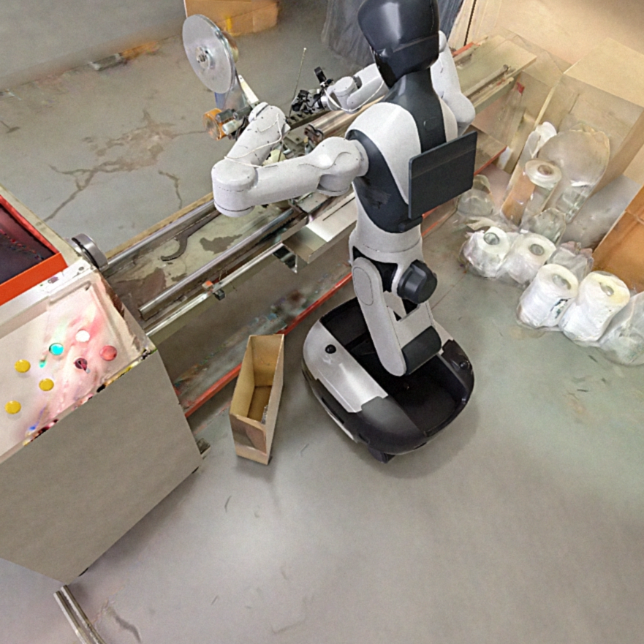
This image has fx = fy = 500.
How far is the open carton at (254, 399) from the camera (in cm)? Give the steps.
Real size ≈ 54.1 cm
Opposite edges: (244, 457), (267, 334)
Apparent size = √((267 - 244)² + (457 - 334)²) = 125 px
Depth = focal length · real size / apparent size = 500 · 54.1 / 125 = 216.4 cm
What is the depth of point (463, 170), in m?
1.46
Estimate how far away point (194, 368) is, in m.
2.15
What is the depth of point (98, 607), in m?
1.79
